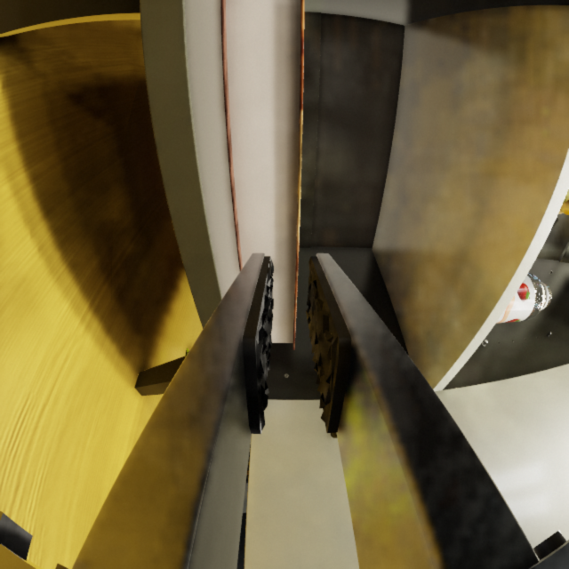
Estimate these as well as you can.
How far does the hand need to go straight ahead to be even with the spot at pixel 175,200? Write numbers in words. Two centimetres
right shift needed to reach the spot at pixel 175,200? Nope
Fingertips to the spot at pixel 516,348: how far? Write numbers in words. Forty-two centimetres
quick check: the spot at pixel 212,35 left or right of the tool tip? Left
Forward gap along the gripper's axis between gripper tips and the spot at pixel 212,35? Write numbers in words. Three centimetres
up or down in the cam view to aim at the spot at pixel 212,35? Up
